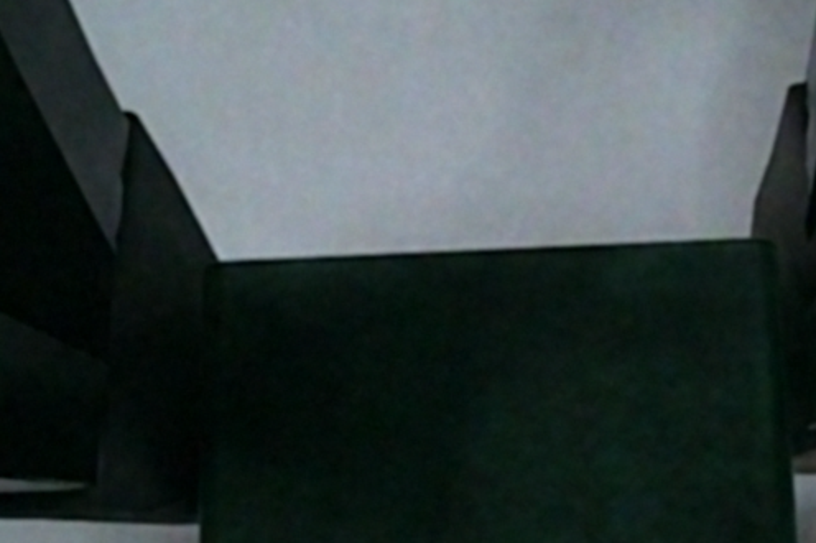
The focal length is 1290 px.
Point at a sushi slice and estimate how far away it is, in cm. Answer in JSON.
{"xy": [405, 478], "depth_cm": 7.7}
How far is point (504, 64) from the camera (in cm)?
13.6
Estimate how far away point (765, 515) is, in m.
0.077
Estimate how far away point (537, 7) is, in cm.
13.7
